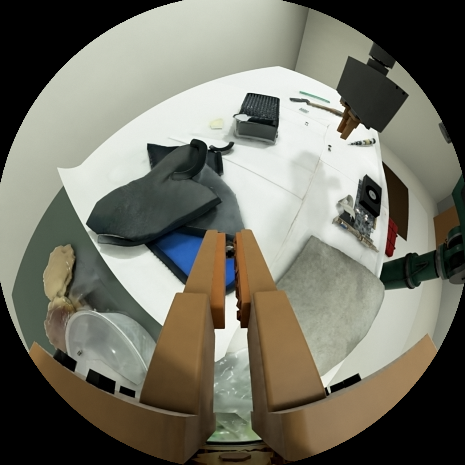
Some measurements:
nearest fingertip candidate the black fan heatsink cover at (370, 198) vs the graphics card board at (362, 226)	graphics card board
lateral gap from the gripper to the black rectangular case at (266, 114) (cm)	right: 8.4
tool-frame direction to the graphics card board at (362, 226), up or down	down
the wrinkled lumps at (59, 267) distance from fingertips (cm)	34.9
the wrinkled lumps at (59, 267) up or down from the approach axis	down
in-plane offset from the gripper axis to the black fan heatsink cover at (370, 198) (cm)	right: 30.2; down: 2.2
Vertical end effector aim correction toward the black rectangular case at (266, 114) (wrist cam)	up
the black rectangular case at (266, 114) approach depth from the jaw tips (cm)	32.6
